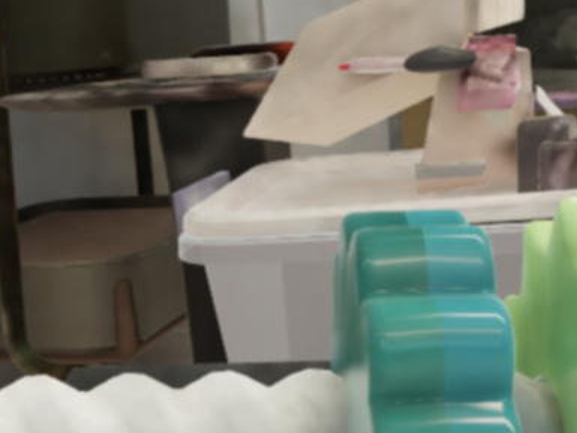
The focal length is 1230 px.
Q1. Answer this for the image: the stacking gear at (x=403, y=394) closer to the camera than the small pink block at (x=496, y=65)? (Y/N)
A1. Y

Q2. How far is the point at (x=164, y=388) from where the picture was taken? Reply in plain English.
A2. Estimated at 0.280 m.

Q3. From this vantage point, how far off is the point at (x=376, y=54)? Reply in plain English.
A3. It's 0.812 m away.

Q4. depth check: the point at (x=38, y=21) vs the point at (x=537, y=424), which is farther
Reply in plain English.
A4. The point at (x=38, y=21), it's more distant.

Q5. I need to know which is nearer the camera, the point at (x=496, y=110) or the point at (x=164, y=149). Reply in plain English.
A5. The point at (x=496, y=110) is nearer.

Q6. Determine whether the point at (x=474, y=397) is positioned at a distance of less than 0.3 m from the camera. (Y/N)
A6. Y

